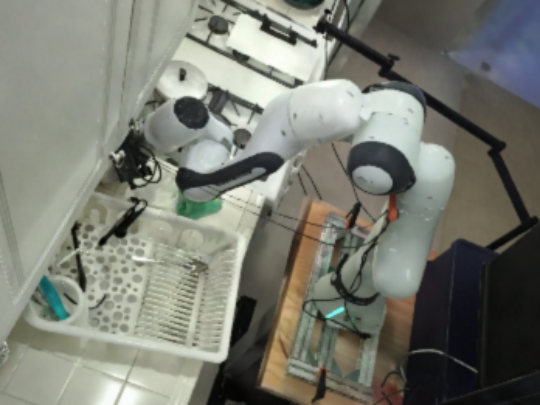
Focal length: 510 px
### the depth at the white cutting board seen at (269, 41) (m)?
1.79 m

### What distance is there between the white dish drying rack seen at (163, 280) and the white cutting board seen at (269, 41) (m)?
0.95 m

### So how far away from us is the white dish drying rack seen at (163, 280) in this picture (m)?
1.24 m

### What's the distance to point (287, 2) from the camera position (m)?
1.92 m

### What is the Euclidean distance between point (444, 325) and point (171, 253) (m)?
0.74 m

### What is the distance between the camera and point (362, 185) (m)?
0.86 m

